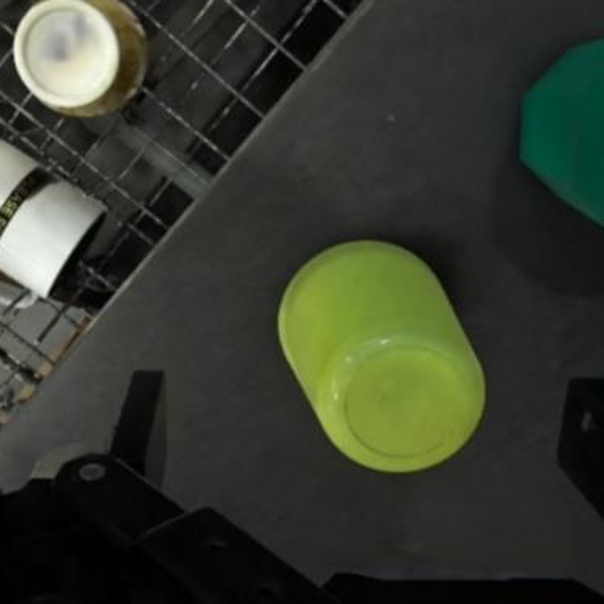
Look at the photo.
The along-axis distance from the fingertips to the surface at [565, 383] works out to 15.2 centimetres.
The straight-line distance between the gripper tips and the yellow mug at [62, 58] is 33.0 centimetres.
The distance from the fingertips to the surface at [40, 447] is 22.4 centimetres.
